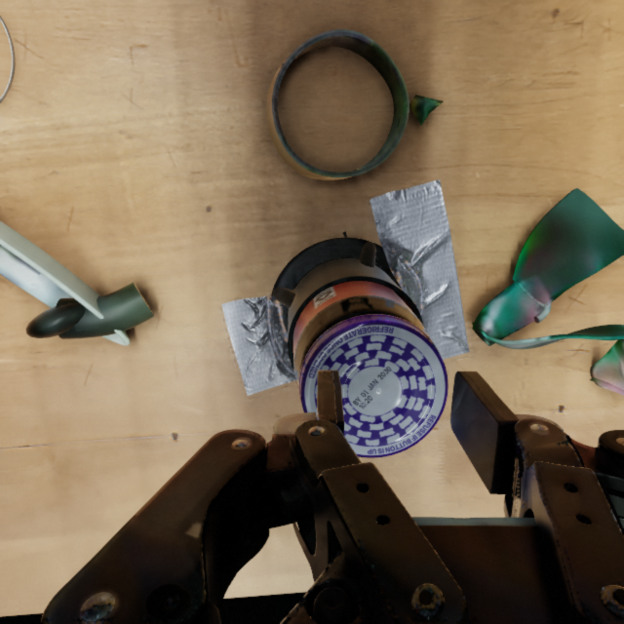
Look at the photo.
Operator: What lateral correction lines the TCP up with the point at column 166, row 409?
Robot: left by 0.133 m
Operator: If the end effector wanted to touch the ring at column 353, row 43, how should it shift along each of its own axes?
Robot: left by 0.001 m, up by 0.148 m, forward by 0.170 m
Operator: Aligning with the point at column 469, row 127. Lateral correction? Vertical correction?
Robot: right by 0.077 m, up by 0.102 m
Operator: Homework: in the wrist camera image, how far above or below the gripper axis is the point at column 166, row 409?
Robot: down by 0.094 m
Operator: What's the forward offset of the point at column 469, row 127 from the fingertips along the tool axis?
Robot: about 0.185 m
Operator: Give the straight-line distance between the black taped holder at column 423, row 287 and the tool tip.
Robot: about 0.188 m
Operator: What is the distance that the fingertips are from the point at column 12, row 391?
Robot: about 0.307 m
Operator: How far past the fingertips, in the pointing direction, is the point at column 166, row 409?
Robot: about 0.175 m
